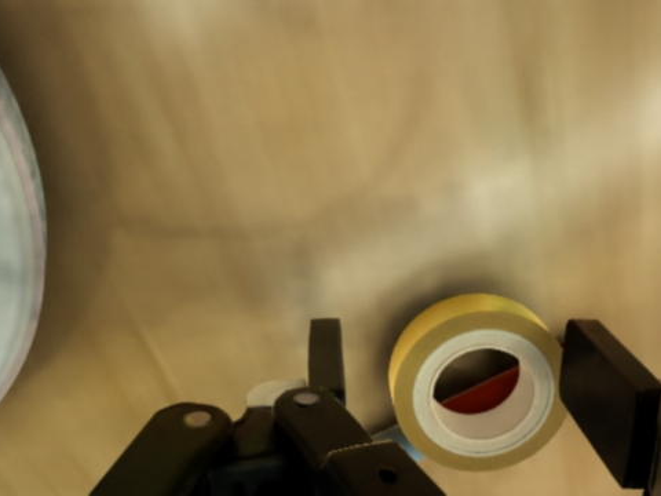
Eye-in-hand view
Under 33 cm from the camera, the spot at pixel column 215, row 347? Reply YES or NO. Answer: YES
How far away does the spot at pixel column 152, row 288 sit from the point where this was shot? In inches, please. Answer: Its depth is about 6.4 in.
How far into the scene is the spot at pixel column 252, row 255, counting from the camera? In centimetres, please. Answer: About 16.2 cm.
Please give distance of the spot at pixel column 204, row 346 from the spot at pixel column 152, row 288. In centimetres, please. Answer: Roughly 2.2 cm in a straight line.
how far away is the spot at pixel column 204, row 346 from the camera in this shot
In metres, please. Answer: I'd estimate 0.174 m.
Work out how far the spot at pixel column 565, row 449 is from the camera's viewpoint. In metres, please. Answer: 0.223 m, roughly.
